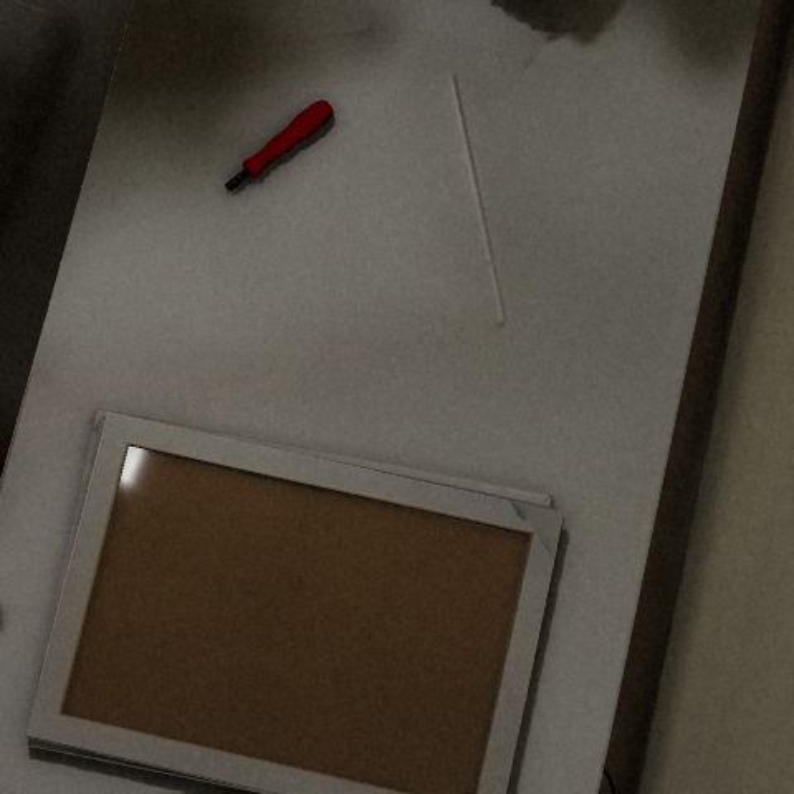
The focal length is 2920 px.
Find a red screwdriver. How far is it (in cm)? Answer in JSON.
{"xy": [301, 123], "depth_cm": 215.8}
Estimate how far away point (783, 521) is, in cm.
167.2
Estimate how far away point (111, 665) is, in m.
2.042
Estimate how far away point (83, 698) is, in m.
2.035
